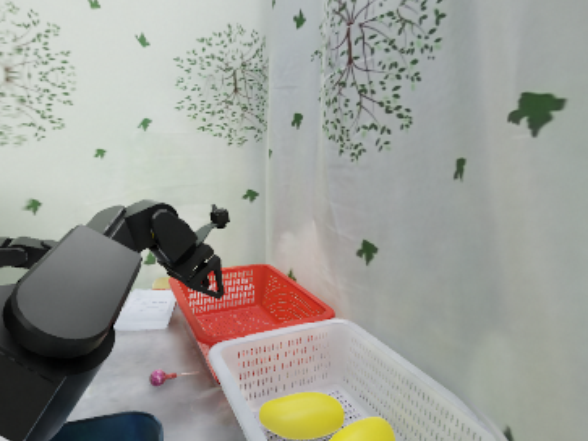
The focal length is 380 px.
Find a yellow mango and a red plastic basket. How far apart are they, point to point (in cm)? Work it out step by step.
Yellow mango: pixel (292, 419), depth ~ 52.5 cm
Red plastic basket: pixel (263, 271), depth ~ 99.9 cm
Offset in the image plane ~ 10.2 cm
Depth offset = 99.9 - 52.5 = 47.4 cm
Straight-line distance = sqrt(offset in the image plane**2 + depth offset**2) = sqrt(10.2**2 + 47.4**2) = 48.5 cm
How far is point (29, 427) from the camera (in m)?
0.277
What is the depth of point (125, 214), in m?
0.558
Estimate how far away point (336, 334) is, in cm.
67.7
